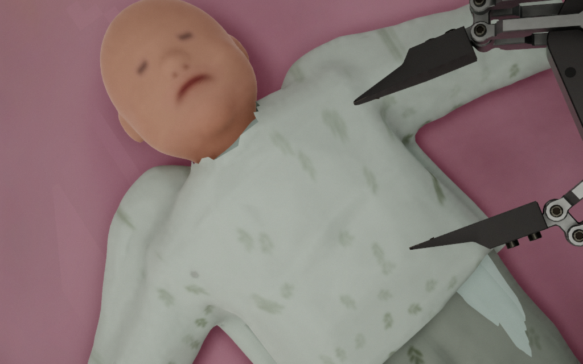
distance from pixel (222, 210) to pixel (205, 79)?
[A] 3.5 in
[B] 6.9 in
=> [A]
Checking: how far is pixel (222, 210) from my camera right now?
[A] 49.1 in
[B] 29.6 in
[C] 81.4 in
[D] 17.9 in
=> [D]
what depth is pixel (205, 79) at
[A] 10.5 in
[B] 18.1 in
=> [B]
